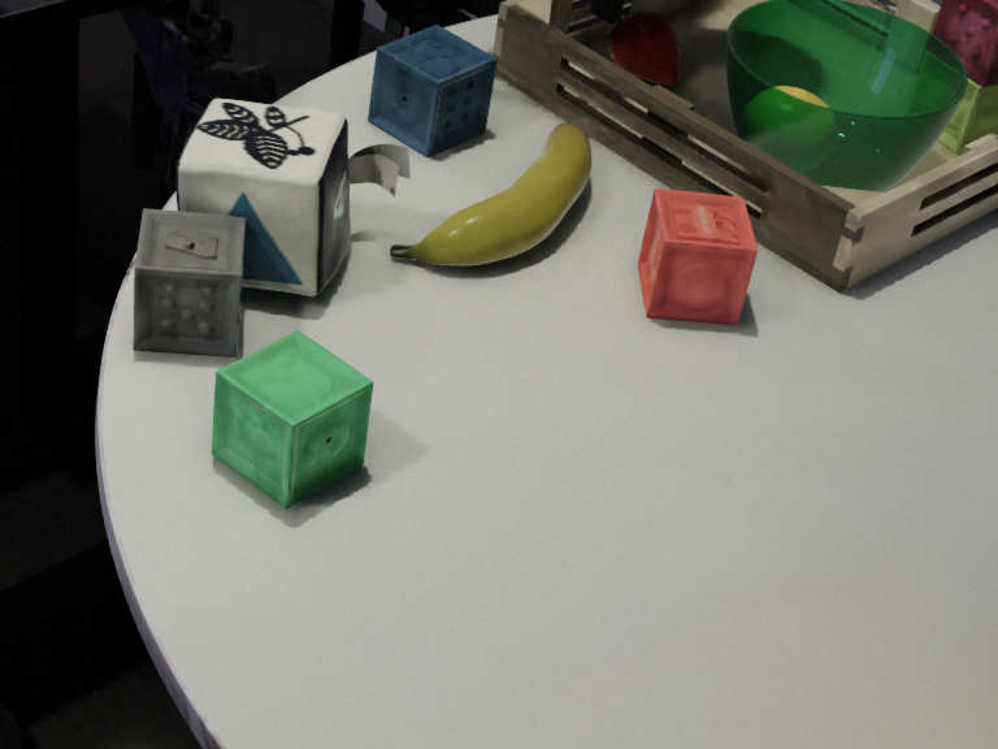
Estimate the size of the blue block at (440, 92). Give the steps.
Actual span ≈ 7.5 cm
Edges: (373, 81), (491, 101)
Apparent span = √((491 − 373)² + (101 − 81)²) = 120 px
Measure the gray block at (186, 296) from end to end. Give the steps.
Actual span ≈ 7.5 cm
Edges: (183, 353), (192, 212)
Apparent span = √((192 − 183)² + (353 − 212)²) = 141 px
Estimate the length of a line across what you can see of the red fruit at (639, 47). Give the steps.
Actual span ≈ 4.7 cm
Edges: (609, 47), (679, 47)
Apparent span = 679 − 609 = 70 px
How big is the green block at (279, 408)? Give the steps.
Actual span ≈ 8.6 cm
Edges: (223, 367), (358, 466)
Apparent span = √((358 − 223)² + (466 − 367)²) = 167 px
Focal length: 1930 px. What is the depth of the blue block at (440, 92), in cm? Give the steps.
Depth = focal length × actual span / apparent span = 1930 × 7.5 / 120 = 120.6 cm
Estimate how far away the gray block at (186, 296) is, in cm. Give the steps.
Depth = focal length × actual span / apparent span = 1930 × 7.5 / 141 = 102.7 cm
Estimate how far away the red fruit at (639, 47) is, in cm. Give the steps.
Depth = focal length × actual span / apparent span = 1930 × 4.7 / 70 = 129.6 cm
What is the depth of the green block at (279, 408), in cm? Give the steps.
Depth = focal length × actual span / apparent span = 1930 × 8.6 / 167 = 99.4 cm
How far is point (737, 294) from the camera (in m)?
1.088
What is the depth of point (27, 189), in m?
1.709
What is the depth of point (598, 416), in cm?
101.7
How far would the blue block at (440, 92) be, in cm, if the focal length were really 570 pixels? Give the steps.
Depth = focal length × actual span / apparent span = 570 × 7.5 / 120 = 35.6 cm
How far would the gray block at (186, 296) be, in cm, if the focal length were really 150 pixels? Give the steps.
Depth = focal length × actual span / apparent span = 150 × 7.5 / 141 = 8.0 cm
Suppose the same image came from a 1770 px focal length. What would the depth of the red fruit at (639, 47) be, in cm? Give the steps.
Depth = focal length × actual span / apparent span = 1770 × 4.7 / 70 = 118.8 cm
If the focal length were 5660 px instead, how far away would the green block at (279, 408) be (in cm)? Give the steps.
Depth = focal length × actual span / apparent span = 5660 × 8.6 / 167 = 291.5 cm
